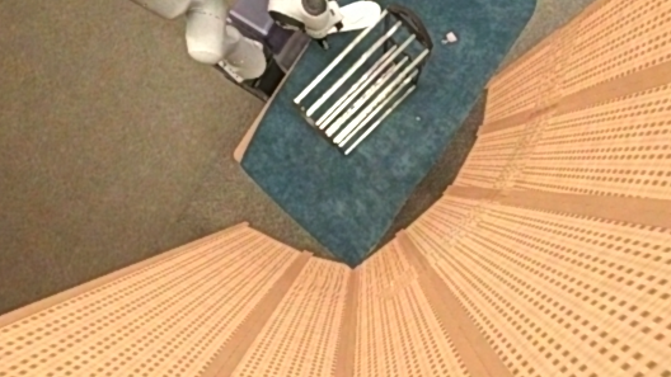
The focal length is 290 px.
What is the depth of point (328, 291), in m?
1.479
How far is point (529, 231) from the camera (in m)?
0.847
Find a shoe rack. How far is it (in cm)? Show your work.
Pixel: (394, 12)
Opposite edges: (317, 131), (423, 25)
Span in the image = √((423 - 317)² + (131 - 25)²) = 150 px
True span ≈ 41.9 cm
Depth = focal length × true span / span in the image = 290 × 41.9 / 150 = 81.0 cm
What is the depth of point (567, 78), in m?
1.103
